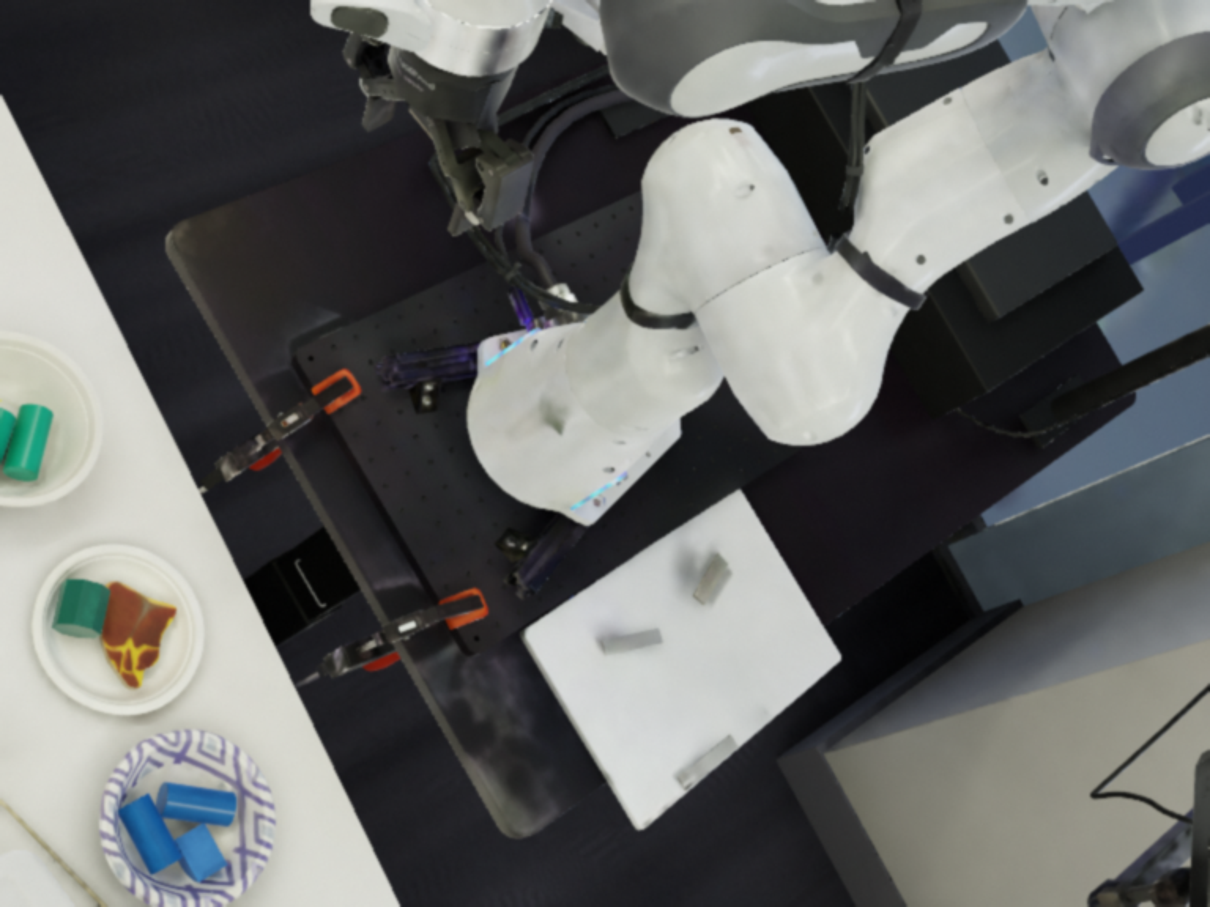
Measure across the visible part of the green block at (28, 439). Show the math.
Real size ≈ 6.6 cm
Opposite edges: (18, 480), (37, 404)
Size in the image = √((37 - 18)² + (480 - 404)²) = 78 px
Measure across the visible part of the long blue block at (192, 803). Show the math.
Real size ≈ 6.6 cm
Opposite edges: (156, 798), (235, 810)
Size in the image = √((235 - 156)² + (810 - 798)²) = 80 px
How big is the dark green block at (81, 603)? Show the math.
Real size ≈ 5.1 cm
Opposite edges: (75, 637), (87, 579)
Size in the image = √((87 - 75)² + (637 - 579)²) = 59 px
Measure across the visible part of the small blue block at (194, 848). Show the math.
Real size ≈ 4.1 cm
Opposite edges: (185, 833), (210, 875)
Size in the image = √((210 - 185)² + (875 - 833)²) = 49 px
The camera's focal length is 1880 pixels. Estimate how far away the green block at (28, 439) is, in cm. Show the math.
Distance from the camera = focal length · real size / size in the image = 1880 · 6.6 / 78 = 159.1 cm
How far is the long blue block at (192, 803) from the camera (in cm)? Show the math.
Distance from the camera = focal length · real size / size in the image = 1880 · 6.6 / 80 = 155.1 cm
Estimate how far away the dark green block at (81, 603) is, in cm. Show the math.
Distance from the camera = focal length · real size / size in the image = 1880 · 5.1 / 59 = 162.5 cm
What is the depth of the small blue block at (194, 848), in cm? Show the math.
Distance from the camera = focal length · real size / size in the image = 1880 · 4.1 / 49 = 157.3 cm
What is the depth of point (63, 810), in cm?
152.9
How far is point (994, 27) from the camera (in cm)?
105.0
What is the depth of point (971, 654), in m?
2.96
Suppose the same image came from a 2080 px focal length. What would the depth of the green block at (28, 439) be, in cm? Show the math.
Distance from the camera = focal length · real size / size in the image = 2080 · 6.6 / 78 = 176.0 cm
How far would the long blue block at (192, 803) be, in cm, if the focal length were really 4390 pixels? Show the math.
Distance from the camera = focal length · real size / size in the image = 4390 · 6.6 / 80 = 362.2 cm
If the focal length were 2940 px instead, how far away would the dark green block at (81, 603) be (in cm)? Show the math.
Distance from the camera = focal length · real size / size in the image = 2940 · 5.1 / 59 = 254.1 cm
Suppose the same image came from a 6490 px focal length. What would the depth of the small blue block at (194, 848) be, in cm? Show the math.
Distance from the camera = focal length · real size / size in the image = 6490 · 4.1 / 49 = 543.0 cm
